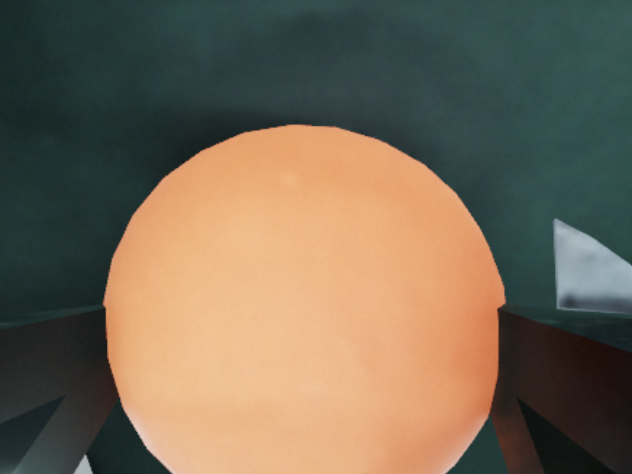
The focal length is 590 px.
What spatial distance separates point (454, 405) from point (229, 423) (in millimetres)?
25

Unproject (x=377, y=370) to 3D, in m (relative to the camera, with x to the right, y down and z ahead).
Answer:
(0.007, 0.014, 0.064)

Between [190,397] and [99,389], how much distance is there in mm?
19

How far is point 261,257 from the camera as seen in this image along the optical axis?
65mm

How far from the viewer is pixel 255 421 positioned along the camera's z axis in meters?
0.07

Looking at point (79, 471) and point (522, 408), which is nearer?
point (522, 408)

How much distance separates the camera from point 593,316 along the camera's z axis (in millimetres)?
62

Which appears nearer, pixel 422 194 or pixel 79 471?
pixel 422 194

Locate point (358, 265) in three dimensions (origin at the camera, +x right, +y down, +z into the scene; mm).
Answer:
(5, 3, 64)

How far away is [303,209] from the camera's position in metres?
0.07

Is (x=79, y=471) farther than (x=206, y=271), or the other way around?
(x=79, y=471)

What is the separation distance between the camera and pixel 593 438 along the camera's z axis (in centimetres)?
4.8

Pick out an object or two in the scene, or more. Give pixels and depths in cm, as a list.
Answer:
- orange fruit (294, 322): 6.3 cm

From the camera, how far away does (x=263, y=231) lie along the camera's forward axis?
0.07m

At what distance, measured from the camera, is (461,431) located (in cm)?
7.2

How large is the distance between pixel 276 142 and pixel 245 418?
0.03m

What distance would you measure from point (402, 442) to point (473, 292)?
0.02 m

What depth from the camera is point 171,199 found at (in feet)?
0.24
